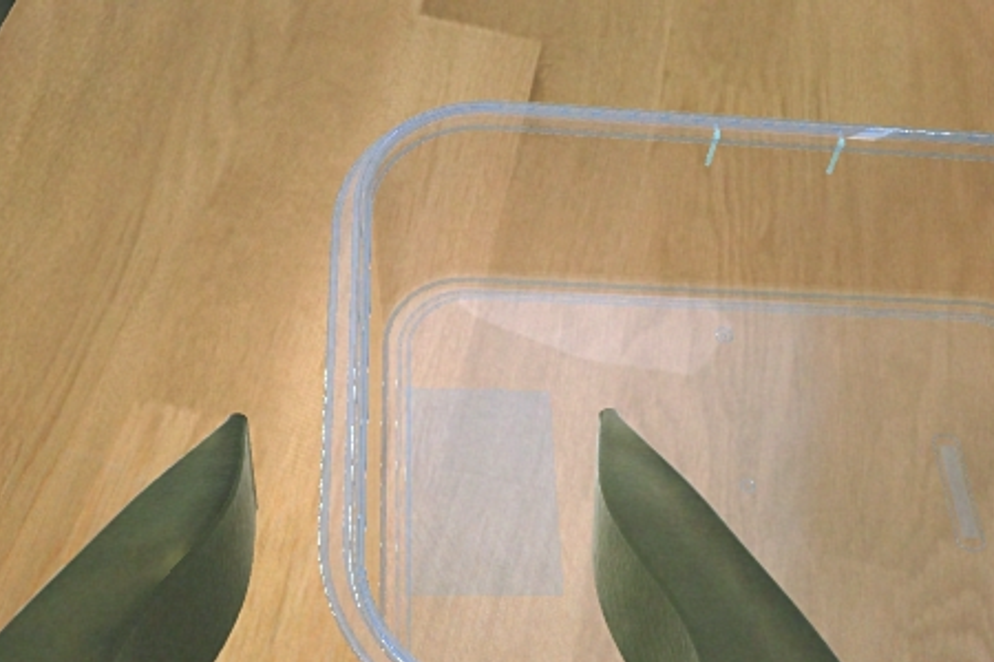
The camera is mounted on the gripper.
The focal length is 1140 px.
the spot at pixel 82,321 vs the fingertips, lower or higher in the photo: Higher
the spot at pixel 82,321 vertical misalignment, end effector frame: 2.3 inches down
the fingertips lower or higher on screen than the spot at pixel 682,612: Higher
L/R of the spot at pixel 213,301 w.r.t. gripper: Left
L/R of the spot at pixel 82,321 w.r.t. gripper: Left
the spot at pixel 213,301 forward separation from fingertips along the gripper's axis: 7.9 inches
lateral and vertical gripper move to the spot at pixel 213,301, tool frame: 3.2 inches to the left / 2.2 inches down
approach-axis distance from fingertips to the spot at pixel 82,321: 7.5 inches
